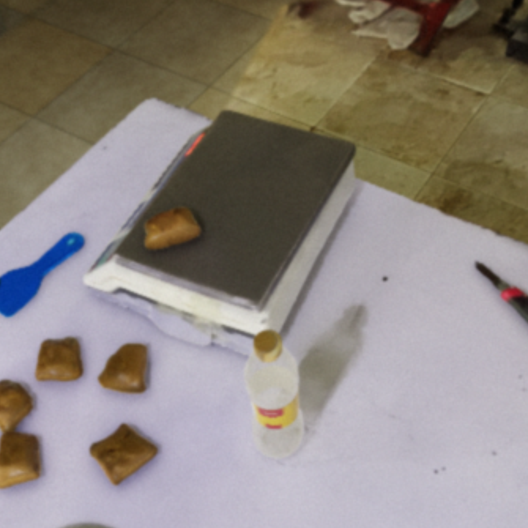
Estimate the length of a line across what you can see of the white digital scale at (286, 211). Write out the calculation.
True size ≈ 37.2 cm
Edge pixels: (166, 332), (276, 122)
Size in pixels = √((276 − 166)² + (332 − 122)²) = 237 px
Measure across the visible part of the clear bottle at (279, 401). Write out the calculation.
True size ≈ 5.6 cm
Edge pixels: (252, 405), (299, 399)
Size in pixels = √((299 − 252)² + (405 − 399)²) = 47 px
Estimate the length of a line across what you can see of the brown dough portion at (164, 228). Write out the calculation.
True size ≈ 7.0 cm
Edge pixels: (146, 235), (195, 219)
Size in pixels = √((195 − 146)² + (235 − 219)²) = 52 px
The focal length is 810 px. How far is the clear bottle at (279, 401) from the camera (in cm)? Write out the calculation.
Depth = focal length × true size ÷ size in pixels = 810 × 5.6 ÷ 47 = 96.5 cm
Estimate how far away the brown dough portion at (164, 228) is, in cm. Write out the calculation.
Depth = focal length × true size ÷ size in pixels = 810 × 7.0 ÷ 52 = 109.0 cm
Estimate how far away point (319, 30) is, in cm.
317.2
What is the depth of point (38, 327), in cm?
118.8
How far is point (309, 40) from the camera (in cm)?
313.6
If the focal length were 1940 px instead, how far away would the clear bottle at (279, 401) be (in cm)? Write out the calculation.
Depth = focal length × true size ÷ size in pixels = 1940 × 5.6 ÷ 47 = 231.1 cm
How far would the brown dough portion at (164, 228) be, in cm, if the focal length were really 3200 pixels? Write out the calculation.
Depth = focal length × true size ÷ size in pixels = 3200 × 7.0 ÷ 52 = 430.8 cm
